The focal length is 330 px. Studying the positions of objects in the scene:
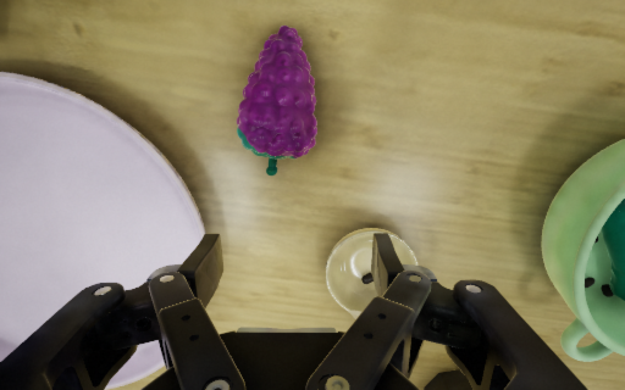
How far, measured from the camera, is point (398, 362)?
9.7 centimetres

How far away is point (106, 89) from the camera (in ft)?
0.709

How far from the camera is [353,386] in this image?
71 mm

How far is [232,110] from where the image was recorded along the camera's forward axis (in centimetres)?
22.0

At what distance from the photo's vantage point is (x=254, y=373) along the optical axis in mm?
82

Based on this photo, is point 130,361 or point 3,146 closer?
point 3,146

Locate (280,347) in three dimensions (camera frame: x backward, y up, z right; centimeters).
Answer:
(-8.9, -4.2, -0.9)

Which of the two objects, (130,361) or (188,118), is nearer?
(188,118)

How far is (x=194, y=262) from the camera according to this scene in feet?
0.432

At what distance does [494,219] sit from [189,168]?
224 mm

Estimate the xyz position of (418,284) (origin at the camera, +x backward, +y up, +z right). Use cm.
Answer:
(-11.3, -3.1, 3.6)

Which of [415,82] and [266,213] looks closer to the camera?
[415,82]

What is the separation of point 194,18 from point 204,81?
0.036 metres

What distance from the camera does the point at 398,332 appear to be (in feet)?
0.286

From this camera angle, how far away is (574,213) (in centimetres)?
19.9

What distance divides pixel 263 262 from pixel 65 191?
0.493ft

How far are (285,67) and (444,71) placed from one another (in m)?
0.105

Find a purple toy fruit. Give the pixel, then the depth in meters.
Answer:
(274, 111), 0.179 meters
